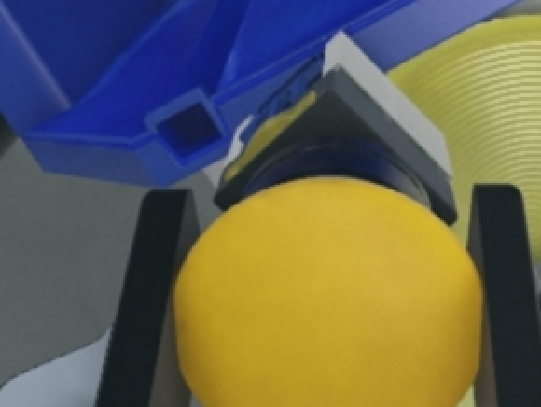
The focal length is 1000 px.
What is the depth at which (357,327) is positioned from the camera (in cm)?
12.3

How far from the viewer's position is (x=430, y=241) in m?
0.120

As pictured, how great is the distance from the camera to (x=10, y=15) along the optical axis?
12.10 inches

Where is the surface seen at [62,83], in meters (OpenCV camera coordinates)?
(-0.064, -0.037, 0.317)

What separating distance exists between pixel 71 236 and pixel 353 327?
117.5cm

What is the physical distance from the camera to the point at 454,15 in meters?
0.227

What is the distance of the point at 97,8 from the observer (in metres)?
0.344

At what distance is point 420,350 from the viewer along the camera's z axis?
0.125m

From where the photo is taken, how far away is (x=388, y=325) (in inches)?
4.85

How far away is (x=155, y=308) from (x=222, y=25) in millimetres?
218

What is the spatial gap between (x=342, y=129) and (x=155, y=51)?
174mm

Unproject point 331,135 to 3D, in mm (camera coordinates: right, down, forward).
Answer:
(9, -11, 156)

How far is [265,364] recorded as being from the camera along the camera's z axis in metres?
0.127
